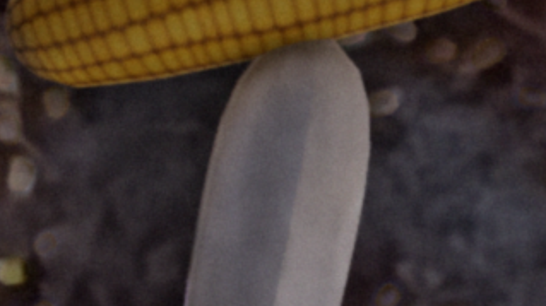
Query: Estimate the camera's range to the yellow corn cob at (x=77, y=24). No need to be exact.
Result: 15 cm
Query: I'd like the distance from the camera to the spot at (x=322, y=142). No need to be exact.
Result: 15 cm
Query: Tell me the distance from the viewpoint to the spot at (x=454, y=4). No need to be exact.
Result: 16 cm
Query: the depth at the spot at (x=261, y=205)? No need to be exact.
Result: 15 cm
Query: i need the depth for the spot at (x=91, y=17)
No need to be exact.
Result: 15 cm
Query: Check: the spot at (x=257, y=113) nearer than 22 cm to camera? Yes or no?
Result: Yes
Query: What's the depth to the spot at (x=252, y=106)? No need to be exact.
Result: 15 cm
